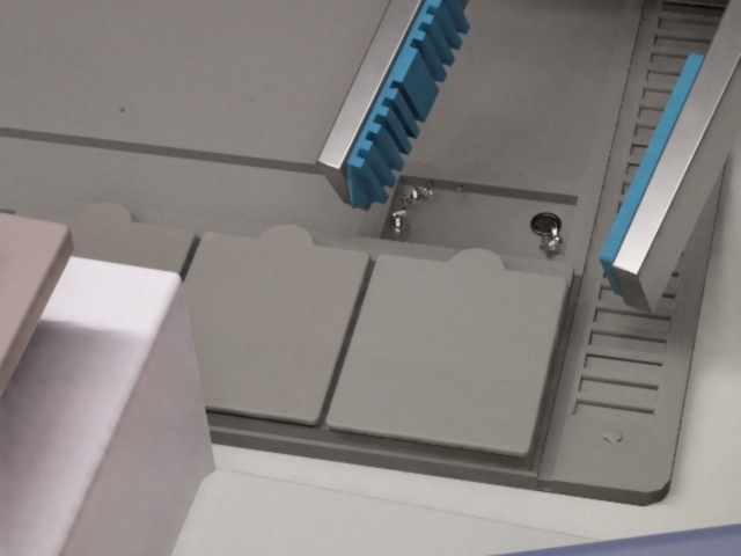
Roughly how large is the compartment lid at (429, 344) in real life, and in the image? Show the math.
Real size ≈ 4.1 cm
Edge pixels: (355, 327), (548, 371)
Apparent size = √((548 − 355)² + (371 − 327)²) = 198 px
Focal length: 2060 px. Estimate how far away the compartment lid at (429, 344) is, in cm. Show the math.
Depth = focal length × real size / apparent size = 2060 × 4.1 / 198 = 42.7 cm
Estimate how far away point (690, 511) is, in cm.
39.9
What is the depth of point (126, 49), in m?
0.502
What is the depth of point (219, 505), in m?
0.219
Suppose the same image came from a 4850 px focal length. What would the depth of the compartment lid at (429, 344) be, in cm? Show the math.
Depth = focal length × real size / apparent size = 4850 × 4.1 / 198 = 100.4 cm
